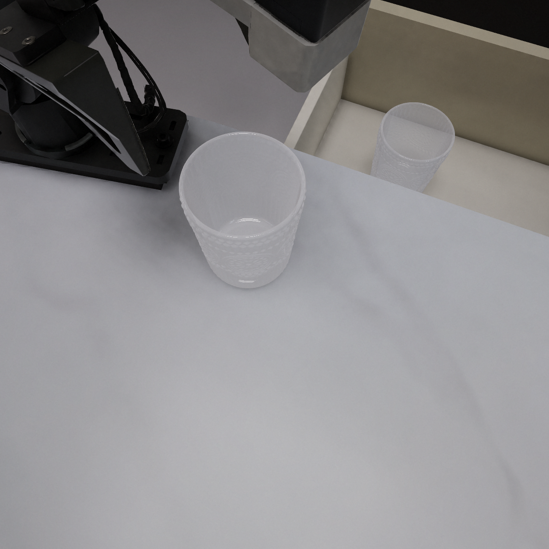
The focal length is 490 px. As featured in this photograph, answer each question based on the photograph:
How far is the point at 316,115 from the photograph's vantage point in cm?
53.9

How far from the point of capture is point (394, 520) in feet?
1.054

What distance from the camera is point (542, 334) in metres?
0.371

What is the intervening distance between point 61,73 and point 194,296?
0.747 feet

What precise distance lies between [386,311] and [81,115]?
251 mm

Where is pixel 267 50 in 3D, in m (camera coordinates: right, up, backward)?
(-0.002, 0.073, -0.161)

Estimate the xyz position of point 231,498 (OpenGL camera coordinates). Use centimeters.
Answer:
(-2.8, -14.6, -32.6)

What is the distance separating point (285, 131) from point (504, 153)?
404mm

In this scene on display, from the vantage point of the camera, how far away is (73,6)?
16.4 cm

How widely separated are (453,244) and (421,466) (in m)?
0.172

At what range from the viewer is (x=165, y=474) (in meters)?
0.331

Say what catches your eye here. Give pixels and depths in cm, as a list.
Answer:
- clear cup (432, 139): 55.9 cm

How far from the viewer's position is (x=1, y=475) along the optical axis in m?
0.329

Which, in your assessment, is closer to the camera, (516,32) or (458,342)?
(458,342)

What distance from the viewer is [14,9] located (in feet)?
0.658

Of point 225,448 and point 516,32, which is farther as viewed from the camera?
point 516,32

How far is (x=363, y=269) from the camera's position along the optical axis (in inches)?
15.35

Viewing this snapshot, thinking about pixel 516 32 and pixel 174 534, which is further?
pixel 516 32
